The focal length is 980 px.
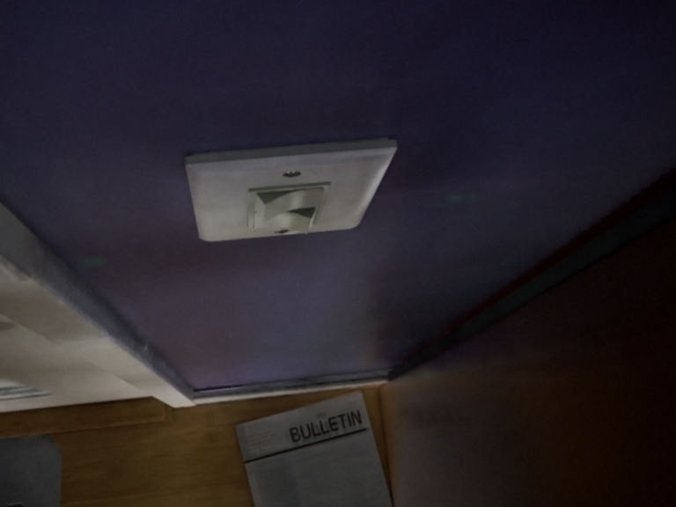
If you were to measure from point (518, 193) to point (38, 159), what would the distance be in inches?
9.37

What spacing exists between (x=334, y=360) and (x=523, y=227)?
2.471 feet

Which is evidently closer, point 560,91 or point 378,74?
point 378,74

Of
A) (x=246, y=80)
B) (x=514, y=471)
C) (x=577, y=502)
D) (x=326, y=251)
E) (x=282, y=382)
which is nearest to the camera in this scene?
(x=246, y=80)

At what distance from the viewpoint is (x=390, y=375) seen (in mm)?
1474

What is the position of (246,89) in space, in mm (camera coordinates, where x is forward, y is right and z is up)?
(304, -29, 51)

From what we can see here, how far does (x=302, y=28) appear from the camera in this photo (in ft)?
0.87

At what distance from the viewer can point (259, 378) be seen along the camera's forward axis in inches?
57.41

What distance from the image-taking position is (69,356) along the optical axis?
0.92 meters

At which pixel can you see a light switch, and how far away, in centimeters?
(343, 206), 43.5 centimeters

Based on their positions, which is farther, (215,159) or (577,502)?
(577,502)

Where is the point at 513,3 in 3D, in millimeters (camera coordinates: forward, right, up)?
(265, 48, 68)

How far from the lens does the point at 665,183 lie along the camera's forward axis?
0.50 meters

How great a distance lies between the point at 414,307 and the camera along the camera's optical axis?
0.86 m

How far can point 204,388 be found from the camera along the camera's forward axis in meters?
1.50

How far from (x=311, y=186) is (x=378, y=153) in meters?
0.04

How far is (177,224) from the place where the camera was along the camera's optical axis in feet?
1.52

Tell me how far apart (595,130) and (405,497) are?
111.1 centimetres
